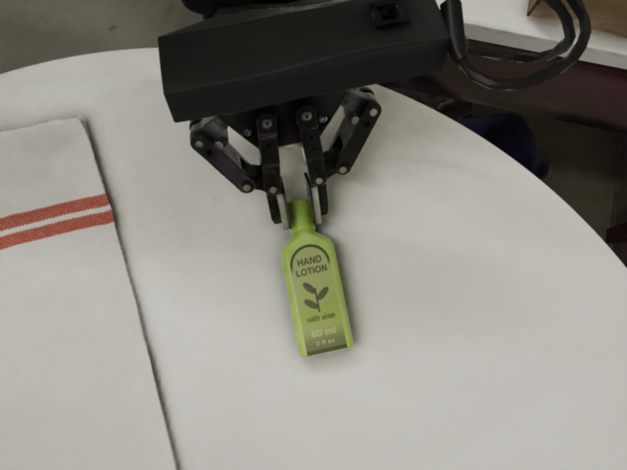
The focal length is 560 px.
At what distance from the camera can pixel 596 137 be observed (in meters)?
1.244

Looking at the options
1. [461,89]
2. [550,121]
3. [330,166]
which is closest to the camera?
[330,166]

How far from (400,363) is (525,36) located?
300 millimetres

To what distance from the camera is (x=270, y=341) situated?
17.42 inches

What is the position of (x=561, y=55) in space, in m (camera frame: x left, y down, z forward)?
(-0.224, -0.162, 0.506)

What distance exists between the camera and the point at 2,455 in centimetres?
42.2

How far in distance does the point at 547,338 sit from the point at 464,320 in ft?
0.221

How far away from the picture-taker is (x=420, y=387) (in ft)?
1.445

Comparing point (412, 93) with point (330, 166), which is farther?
point (412, 93)

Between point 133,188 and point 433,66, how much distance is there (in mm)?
282

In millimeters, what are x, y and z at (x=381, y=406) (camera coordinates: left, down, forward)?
(-53, 134, 438)

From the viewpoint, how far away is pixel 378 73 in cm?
26.3

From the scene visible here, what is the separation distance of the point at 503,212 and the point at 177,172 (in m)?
0.269

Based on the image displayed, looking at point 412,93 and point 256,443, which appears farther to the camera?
point 412,93

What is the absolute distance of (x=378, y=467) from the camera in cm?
43.2

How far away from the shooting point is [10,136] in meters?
0.443

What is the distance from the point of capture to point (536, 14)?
476mm

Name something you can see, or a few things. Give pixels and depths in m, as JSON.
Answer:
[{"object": "green bottle", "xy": [322, 278], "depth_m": 0.423}]
